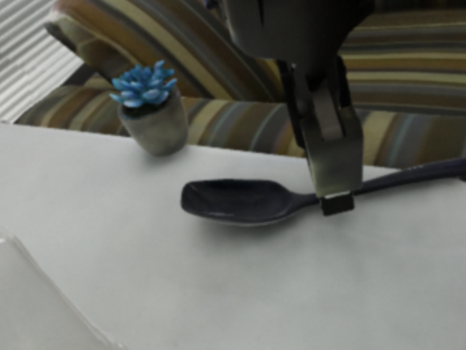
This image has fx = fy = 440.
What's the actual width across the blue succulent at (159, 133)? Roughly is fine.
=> 6 cm
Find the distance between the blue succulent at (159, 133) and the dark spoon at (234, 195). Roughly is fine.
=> 10 cm
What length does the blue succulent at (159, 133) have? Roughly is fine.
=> 8 cm
